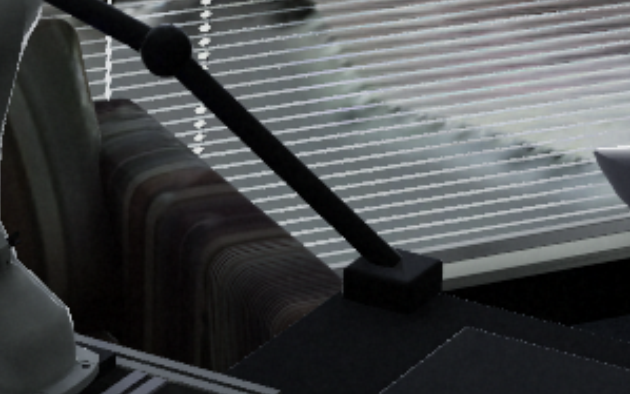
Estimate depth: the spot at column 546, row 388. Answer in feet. 11.7 feet
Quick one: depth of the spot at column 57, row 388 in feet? 11.2 feet
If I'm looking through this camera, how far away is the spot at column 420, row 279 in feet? 12.4 feet
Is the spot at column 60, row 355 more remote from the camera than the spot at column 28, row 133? no
